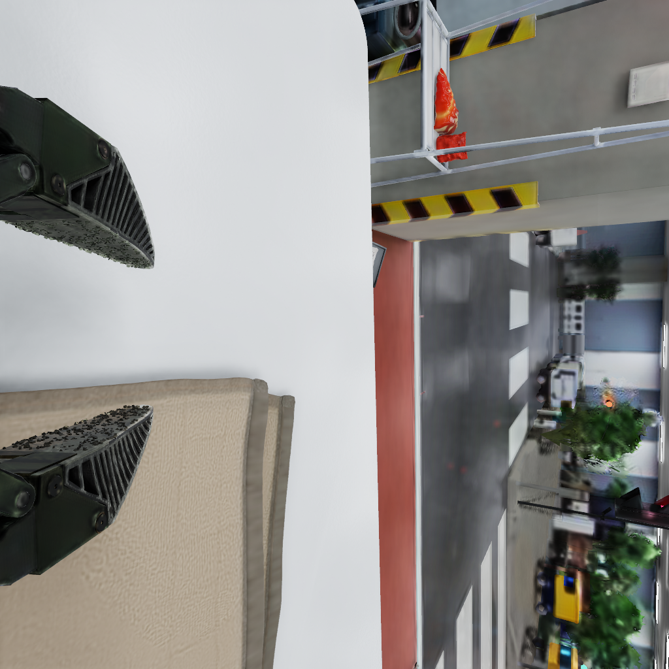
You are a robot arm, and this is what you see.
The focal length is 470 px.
the snack bag at pixel x=445, y=106 range from camera	68 inches
the spot at x=309, y=347 vs the rack at pixel x=432, y=48 farther	The rack at pixel x=432, y=48
the spot at x=365, y=444 vs the spot at x=166, y=470 depth delta	9 inches
depth of the spot at x=190, y=255	11 inches
